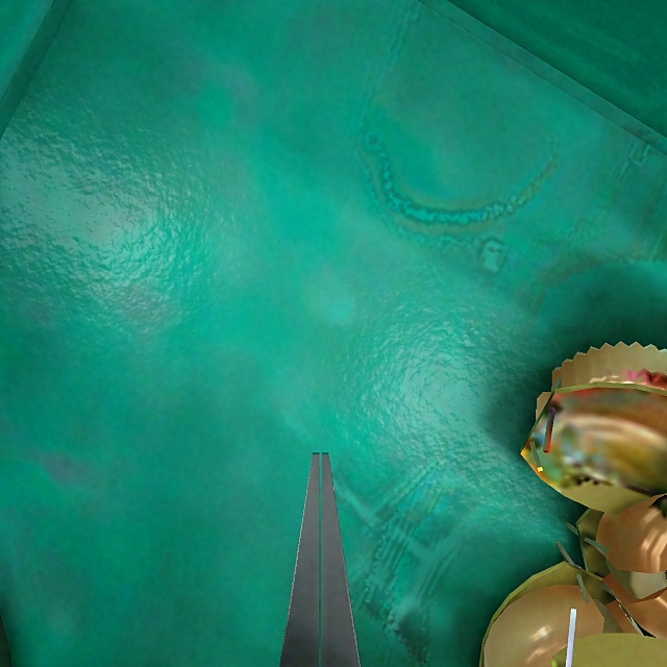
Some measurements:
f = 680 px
i need the depth for pixel (176, 73)
Measure in mm.
around 126 mm

Of pixel (430, 477) and pixel (626, 421), which has the smaller depth?
pixel (626, 421)

Need the closer of pixel (344, 591) and pixel (68, 18) to the camera.
pixel (344, 591)

Straight-line distance, pixel (337, 271) to pixel (176, 73)? Measure in mm.
around 47 mm

If I'm looking through this camera, how far away is pixel (258, 317)? Measure in mm.
around 131 mm

Is pixel (337, 271) more distant from the camera than 200 mm? (yes/no)
no

